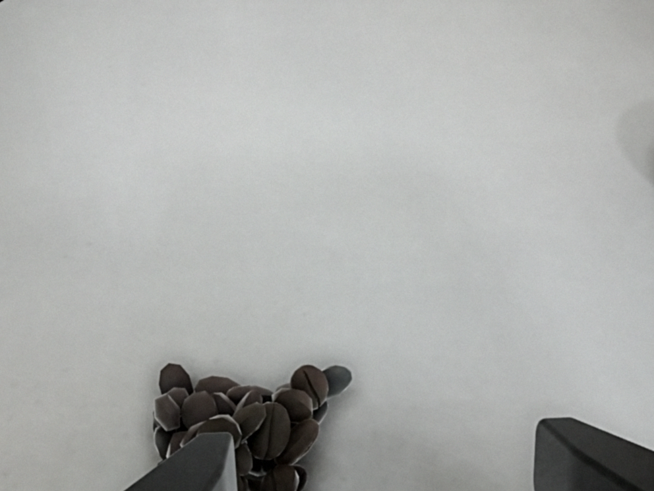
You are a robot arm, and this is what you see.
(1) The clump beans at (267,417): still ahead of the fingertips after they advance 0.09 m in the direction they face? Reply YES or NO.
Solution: NO
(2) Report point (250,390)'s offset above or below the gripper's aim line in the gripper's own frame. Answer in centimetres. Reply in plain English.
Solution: The up/down offset of point (250,390) from the tool axis, in the gripper frame, is 1.2 cm down.
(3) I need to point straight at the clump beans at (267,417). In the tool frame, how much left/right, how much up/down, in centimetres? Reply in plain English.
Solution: To line the gripper up with the clump beans at (267,417) in its own frame, it should move 1.5 cm left and 1.1 cm down.
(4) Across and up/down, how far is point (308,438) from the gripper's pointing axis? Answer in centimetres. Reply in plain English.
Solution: The sideways and vertical offset from the gripper's axis to point (308,438) is 0.8 cm left and 1.6 cm down.
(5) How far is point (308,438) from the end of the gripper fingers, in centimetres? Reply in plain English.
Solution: Measured at the fingertips, my distance to point (308,438) is 4.3 cm.
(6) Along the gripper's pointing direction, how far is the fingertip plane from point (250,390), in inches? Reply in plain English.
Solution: Along the tool axis, point (250,390) sits beyond the tool tip by 2.0 in.
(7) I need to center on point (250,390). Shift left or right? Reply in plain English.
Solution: Point (250,390) lies to the gripper's left.
